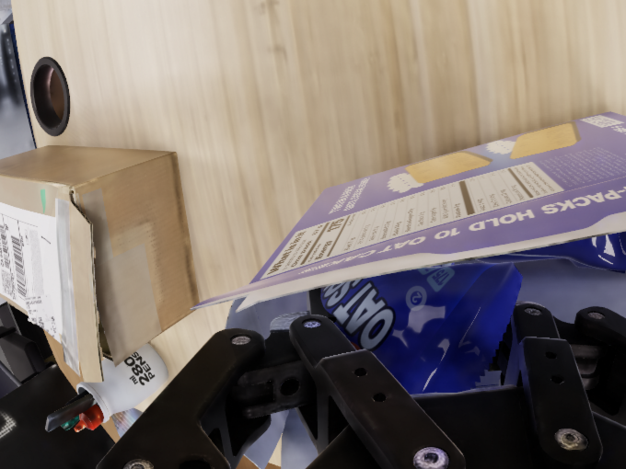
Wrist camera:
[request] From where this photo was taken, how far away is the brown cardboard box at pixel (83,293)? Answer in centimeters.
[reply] 32.4 centimeters
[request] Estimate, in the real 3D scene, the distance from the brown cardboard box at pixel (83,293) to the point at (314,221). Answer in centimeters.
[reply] 21.2 centimeters
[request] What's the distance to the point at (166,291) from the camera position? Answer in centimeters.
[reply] 41.4 centimeters
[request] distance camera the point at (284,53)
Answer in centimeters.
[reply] 31.4 centimeters
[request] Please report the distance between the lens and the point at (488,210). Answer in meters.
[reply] 0.135 meters
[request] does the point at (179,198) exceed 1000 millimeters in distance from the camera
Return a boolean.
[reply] false
